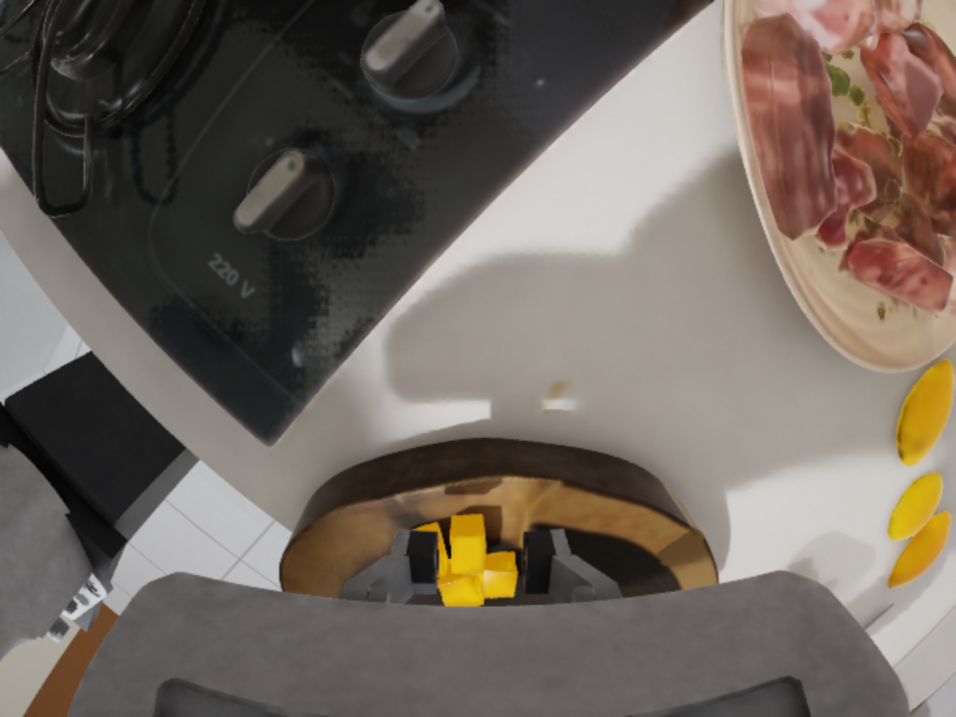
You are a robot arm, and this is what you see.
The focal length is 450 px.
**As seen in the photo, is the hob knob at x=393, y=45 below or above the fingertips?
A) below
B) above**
B

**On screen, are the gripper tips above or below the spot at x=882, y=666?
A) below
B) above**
B

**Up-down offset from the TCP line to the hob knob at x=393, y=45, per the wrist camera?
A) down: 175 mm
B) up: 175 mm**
B

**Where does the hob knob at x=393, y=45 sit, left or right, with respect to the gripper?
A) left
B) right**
A

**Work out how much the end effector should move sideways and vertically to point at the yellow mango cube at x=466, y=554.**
left: 6 mm; down: 17 mm

